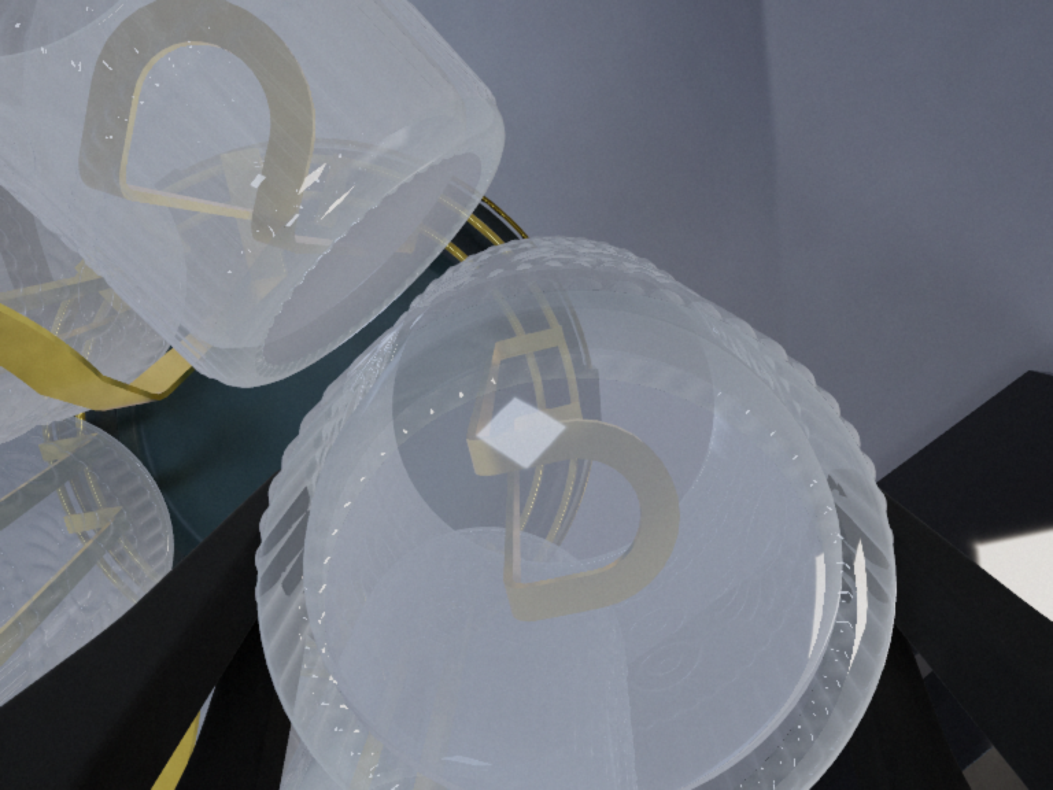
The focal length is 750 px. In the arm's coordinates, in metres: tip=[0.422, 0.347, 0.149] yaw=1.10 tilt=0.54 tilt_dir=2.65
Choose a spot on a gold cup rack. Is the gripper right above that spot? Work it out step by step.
Gold cup rack: pixel (23, 355)
Where the gripper would land: (535, 347)
Error right in the picture ~ -0.089 m
Error up in the picture ~ 0.016 m
Picture right, in the arm's axes = (cos(yaw), sin(yaw)) = (cos(1.10), sin(1.10)) = (0.454, 0.891)
Picture up, in the arm's axes = (-sin(yaw), cos(yaw)) = (-0.891, 0.454)
Move = error right * picture right + error up * picture up = -0.089 * (0.454, 0.891) + 0.016 * (-0.891, 0.454) = (-0.055, -0.072) m
New position = tip + move = (0.422, 0.347) + (-0.055, -0.072) = (0.367, 0.275) m
Distance to move = sqrt((-0.055)**2 + (-0.072)**2) = 0.091 m
Lined up (within 0.02 m)? 0.091 >= 0.02, so no
